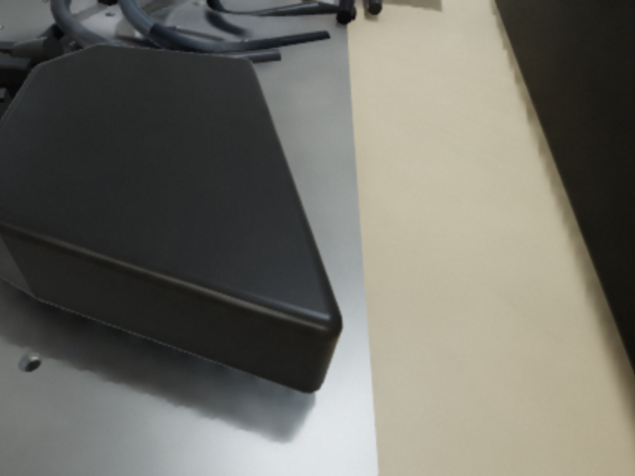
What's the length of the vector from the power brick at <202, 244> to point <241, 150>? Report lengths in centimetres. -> 3.6
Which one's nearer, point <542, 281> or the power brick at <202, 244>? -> power brick at <202, 244>
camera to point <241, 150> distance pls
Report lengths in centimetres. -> 11.9
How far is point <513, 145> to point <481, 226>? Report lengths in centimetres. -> 6.9
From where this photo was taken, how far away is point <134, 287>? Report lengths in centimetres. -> 9.2
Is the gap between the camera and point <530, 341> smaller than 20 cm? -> Yes.
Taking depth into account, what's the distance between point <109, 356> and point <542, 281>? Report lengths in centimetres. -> 14.2
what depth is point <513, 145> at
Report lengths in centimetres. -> 21.9
